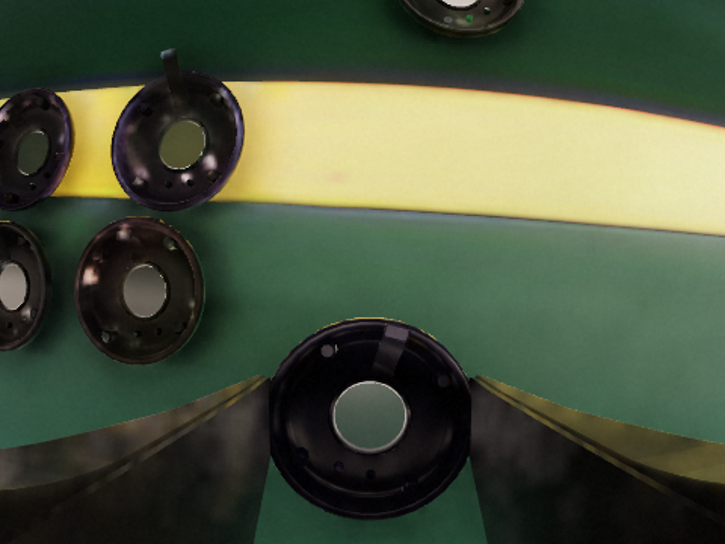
What depth would a depth sensor at the camera report for the spot at pixel <570, 29> (inches)? Answer: 5.7 inches or so.
How far away does the spot at pixel <633, 17> sit from the point where this was shot (inches)? Answer: The depth is 5.7 inches.
Which is closer to the camera if you compare the spot at pixel <316, 446> and the spot at pixel <697, 132>? Answer: The spot at pixel <316, 446>.
Depth to the spot at pixel <456, 27>, please. Answer in inches. Answer: Roughly 5.3 inches from the viewpoint.
Say how far the spot at pixel <268, 248> is from the spot at pixel <503, 325>. Answer in inches. Answer: Around 2.8 inches, point to point.
What is the distance between the spot at pixel <633, 17> and the spot at pixel <570, 29>, measured point to point (inches)? Answer: About 1.1 inches apart.
